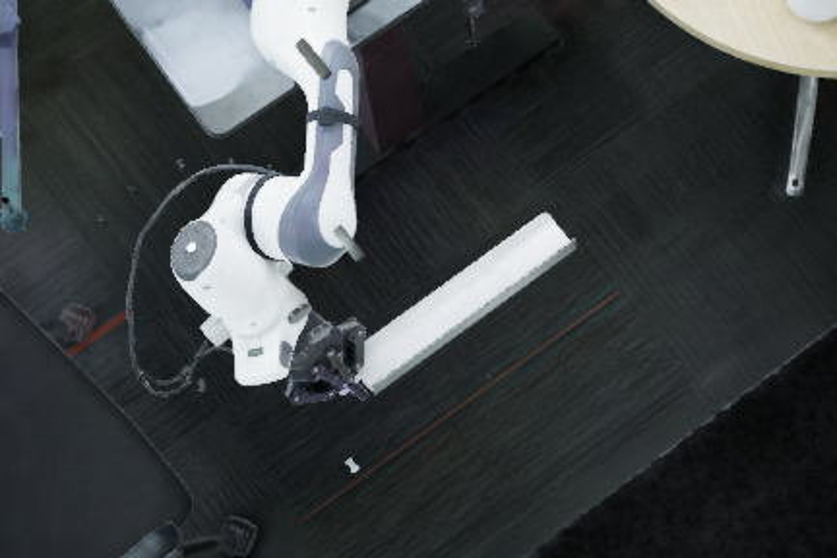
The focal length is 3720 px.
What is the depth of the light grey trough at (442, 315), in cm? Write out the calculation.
Physical span ≈ 30.5 cm
Opposite edges: (360, 375), (561, 229)
Span in the image = √((561 − 360)² + (375 − 229)²) = 248 px
Distance = focal length × physical span ÷ span in the image = 3720 × 30.5 ÷ 248 = 457.5 cm
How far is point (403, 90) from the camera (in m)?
5.488
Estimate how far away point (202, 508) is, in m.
5.545
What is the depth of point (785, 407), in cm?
557.2
